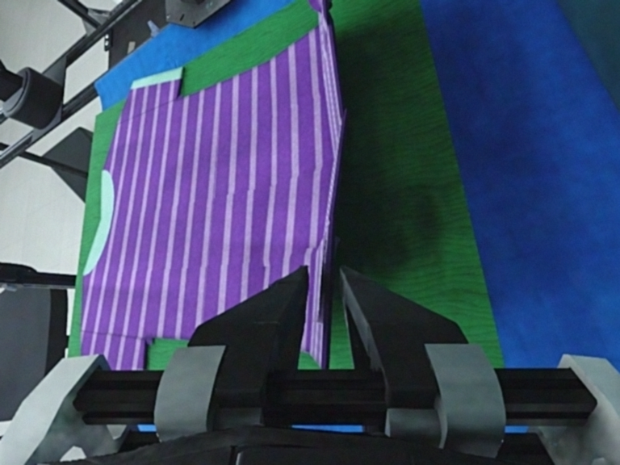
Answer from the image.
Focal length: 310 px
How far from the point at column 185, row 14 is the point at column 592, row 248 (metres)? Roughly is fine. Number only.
0.64
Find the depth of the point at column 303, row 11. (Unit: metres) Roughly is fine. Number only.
0.33
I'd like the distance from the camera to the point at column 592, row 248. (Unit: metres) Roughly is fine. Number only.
0.25
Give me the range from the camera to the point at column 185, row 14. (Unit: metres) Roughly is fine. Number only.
0.53
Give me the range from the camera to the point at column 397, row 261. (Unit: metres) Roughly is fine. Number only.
0.23
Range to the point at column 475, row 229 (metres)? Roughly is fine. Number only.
0.29
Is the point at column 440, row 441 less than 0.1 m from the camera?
yes
